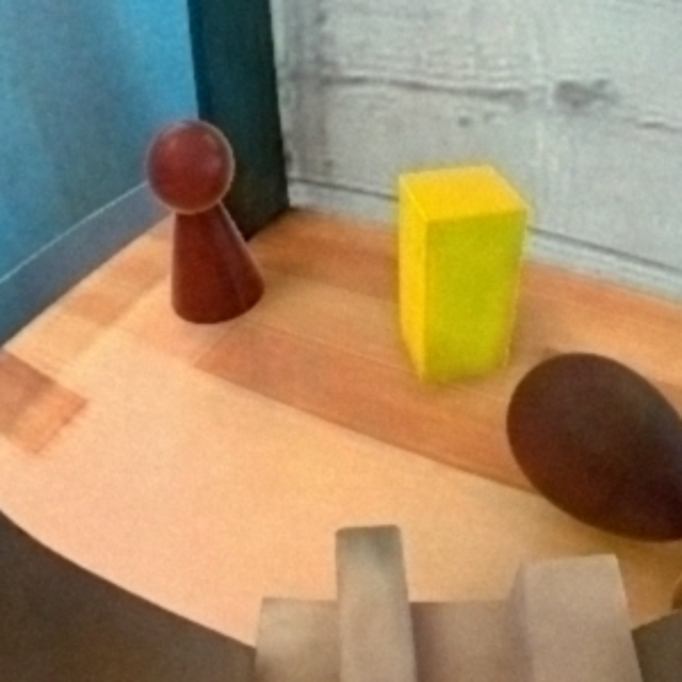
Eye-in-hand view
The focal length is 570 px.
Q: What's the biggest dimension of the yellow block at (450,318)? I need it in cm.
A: 6.4 cm
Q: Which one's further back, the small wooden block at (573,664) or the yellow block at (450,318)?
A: The yellow block
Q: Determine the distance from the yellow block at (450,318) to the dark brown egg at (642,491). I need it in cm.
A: 7.3 cm
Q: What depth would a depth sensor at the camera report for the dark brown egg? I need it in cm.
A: 11.4 cm
